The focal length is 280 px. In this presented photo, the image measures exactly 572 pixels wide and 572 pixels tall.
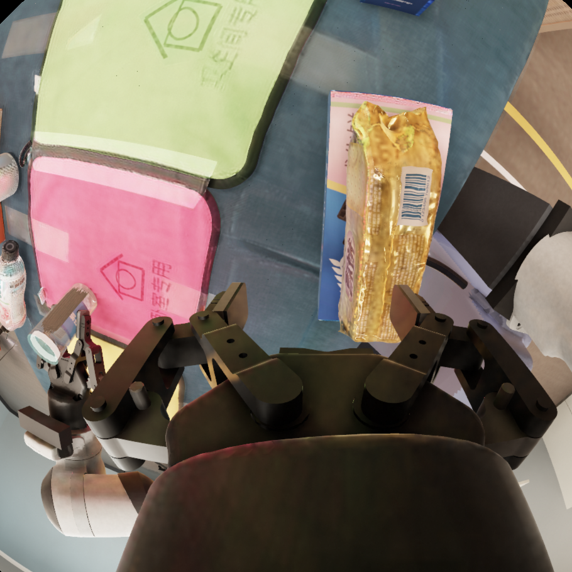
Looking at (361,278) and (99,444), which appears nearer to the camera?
(361,278)

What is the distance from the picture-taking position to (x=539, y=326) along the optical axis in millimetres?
225

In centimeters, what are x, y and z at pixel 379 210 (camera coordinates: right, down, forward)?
(5.7, -4.6, 15.8)

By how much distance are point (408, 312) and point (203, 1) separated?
294mm

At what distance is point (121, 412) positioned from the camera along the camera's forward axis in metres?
0.061

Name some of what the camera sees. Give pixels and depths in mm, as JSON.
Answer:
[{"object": "drink bottle", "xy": [9, 288], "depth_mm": 281}, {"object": "gold biscuit pack", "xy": [393, 149], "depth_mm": 142}]

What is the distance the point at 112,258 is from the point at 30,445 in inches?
11.23

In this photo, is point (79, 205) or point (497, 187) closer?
point (79, 205)

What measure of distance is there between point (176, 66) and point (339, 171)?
0.179m

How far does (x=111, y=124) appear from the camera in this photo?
0.209 m

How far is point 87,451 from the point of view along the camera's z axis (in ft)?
0.903

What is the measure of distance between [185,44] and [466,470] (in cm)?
29.9

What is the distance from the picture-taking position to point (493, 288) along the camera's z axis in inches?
11.43

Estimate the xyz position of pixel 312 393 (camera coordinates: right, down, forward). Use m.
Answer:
(0.007, 0.028, 0.068)

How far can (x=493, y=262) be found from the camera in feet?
0.965

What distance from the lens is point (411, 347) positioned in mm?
75

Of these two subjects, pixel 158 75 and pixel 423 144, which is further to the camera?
pixel 158 75

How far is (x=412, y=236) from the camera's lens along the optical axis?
16.5 centimetres
